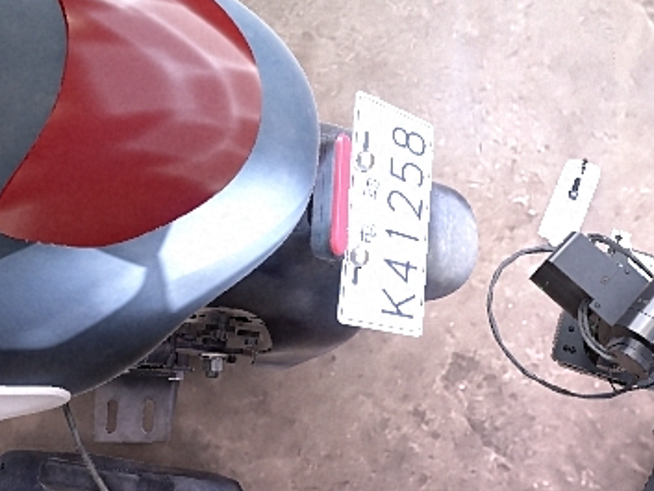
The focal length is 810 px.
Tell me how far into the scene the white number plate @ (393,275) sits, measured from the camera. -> 62.9cm or so.
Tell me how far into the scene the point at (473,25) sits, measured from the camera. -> 108.7cm or so.
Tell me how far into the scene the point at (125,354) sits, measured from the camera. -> 45.7cm or so.
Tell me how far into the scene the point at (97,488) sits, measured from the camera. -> 84.5cm or so.
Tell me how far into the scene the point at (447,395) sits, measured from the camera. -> 90.6cm or so.
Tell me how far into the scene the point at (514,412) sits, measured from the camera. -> 88.2cm or so.
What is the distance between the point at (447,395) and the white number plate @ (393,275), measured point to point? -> It's about 32.3cm.
